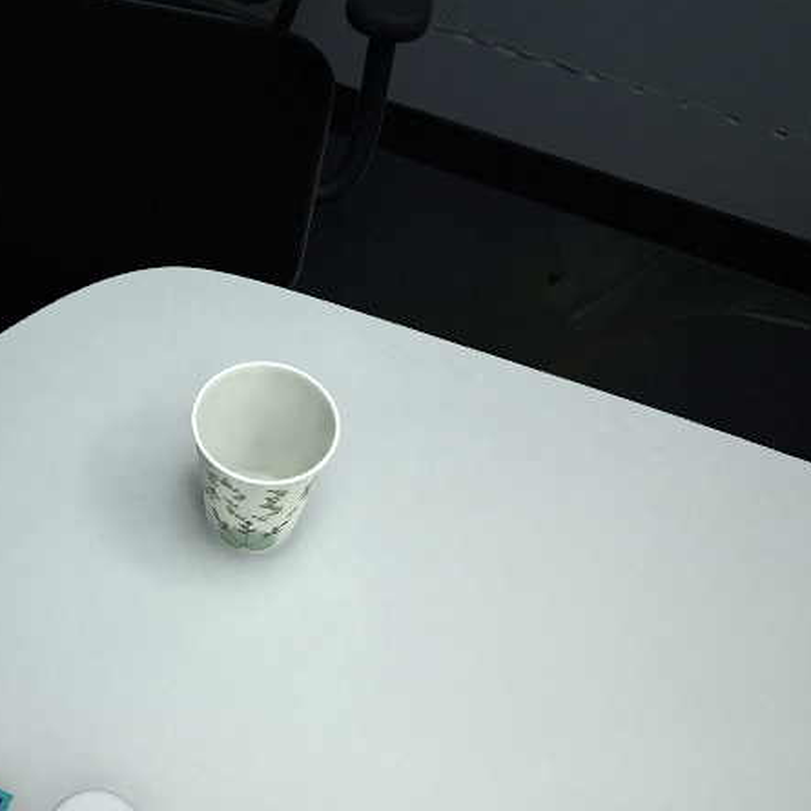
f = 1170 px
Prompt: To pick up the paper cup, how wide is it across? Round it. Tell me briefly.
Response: roughly 8 cm

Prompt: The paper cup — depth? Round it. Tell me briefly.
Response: The depth is 67 cm.

